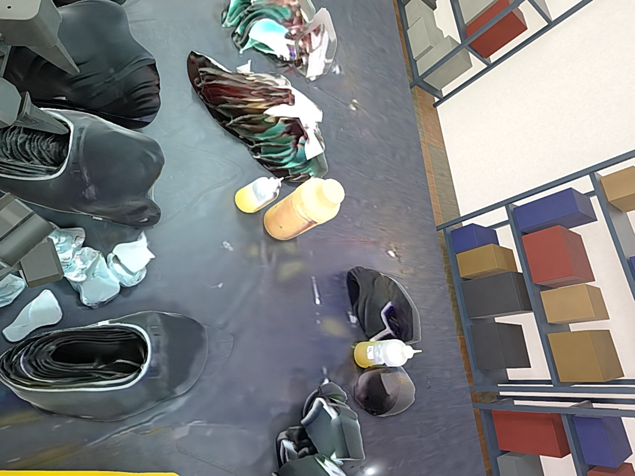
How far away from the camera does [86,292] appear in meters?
0.615

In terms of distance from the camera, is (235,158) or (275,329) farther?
(235,158)

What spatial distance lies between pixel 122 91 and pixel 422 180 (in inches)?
41.97

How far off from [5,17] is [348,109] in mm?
1037

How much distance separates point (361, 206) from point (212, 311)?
1.929 feet

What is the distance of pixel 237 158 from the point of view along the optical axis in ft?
2.963

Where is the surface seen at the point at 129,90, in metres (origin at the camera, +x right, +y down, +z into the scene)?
(-0.356, -0.279, 0.675)

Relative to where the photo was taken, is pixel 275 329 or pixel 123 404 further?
pixel 275 329

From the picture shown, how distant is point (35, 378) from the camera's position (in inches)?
19.51

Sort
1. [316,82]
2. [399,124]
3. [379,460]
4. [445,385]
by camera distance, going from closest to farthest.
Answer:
[379,460]
[445,385]
[316,82]
[399,124]

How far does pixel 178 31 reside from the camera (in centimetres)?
90.8

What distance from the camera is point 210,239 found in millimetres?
795

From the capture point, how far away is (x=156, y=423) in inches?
24.50

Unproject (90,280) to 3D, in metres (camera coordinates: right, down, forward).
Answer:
(-0.395, 0.075, 0.621)

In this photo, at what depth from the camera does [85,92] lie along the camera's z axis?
64.6 centimetres

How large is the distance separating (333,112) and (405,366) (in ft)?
2.720

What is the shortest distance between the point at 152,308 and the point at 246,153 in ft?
1.467

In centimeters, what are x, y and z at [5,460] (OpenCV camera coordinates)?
(-43.8, 31.2, 50.1)

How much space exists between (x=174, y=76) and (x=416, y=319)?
91.0 cm

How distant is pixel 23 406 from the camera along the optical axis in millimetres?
531

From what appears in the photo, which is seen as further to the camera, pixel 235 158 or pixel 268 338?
pixel 235 158

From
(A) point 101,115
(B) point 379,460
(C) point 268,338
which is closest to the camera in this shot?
(A) point 101,115

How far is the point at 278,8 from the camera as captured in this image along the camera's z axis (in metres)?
1.040
